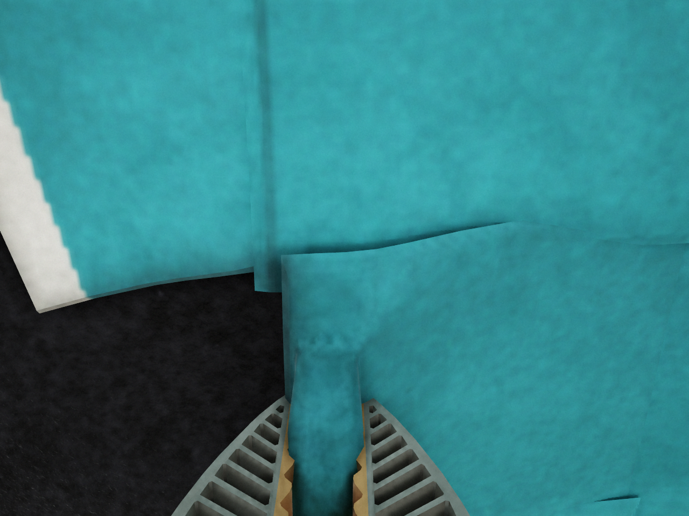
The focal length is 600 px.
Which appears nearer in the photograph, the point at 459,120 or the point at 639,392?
the point at 459,120

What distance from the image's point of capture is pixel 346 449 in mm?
86

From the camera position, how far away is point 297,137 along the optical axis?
9.7cm

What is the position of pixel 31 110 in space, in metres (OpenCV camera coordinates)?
(-0.053, -0.025, 0.103)

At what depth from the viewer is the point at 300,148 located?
0.321 feet

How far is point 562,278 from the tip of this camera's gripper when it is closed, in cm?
5.4

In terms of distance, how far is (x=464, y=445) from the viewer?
12.1 centimetres

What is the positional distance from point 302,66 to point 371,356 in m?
0.047

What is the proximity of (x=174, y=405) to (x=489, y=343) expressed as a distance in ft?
0.239

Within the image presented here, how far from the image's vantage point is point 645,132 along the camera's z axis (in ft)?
0.346

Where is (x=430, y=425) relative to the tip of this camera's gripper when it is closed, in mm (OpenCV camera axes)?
(19, -1, 11)

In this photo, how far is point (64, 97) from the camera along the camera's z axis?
101 mm

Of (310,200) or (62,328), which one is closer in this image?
(310,200)

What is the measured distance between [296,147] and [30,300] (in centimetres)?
7.1

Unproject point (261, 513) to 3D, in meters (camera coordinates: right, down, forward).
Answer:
(-0.011, 0.033, 0.078)

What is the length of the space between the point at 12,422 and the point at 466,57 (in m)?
0.128

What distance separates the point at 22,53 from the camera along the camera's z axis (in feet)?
0.327

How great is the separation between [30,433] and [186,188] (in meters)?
0.081

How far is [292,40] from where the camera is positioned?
9.3 cm

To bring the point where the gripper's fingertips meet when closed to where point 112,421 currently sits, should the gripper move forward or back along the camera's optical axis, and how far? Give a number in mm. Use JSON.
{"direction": "forward", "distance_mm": 38}

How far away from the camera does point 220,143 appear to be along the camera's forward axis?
10.0 cm

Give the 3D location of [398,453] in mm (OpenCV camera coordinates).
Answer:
(8, 29, 89)

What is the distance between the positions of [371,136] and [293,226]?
0.77 inches

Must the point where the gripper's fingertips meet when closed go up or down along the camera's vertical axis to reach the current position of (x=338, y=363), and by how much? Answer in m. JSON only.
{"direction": "up", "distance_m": 0.017}

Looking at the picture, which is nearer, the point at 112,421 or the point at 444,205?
the point at 444,205
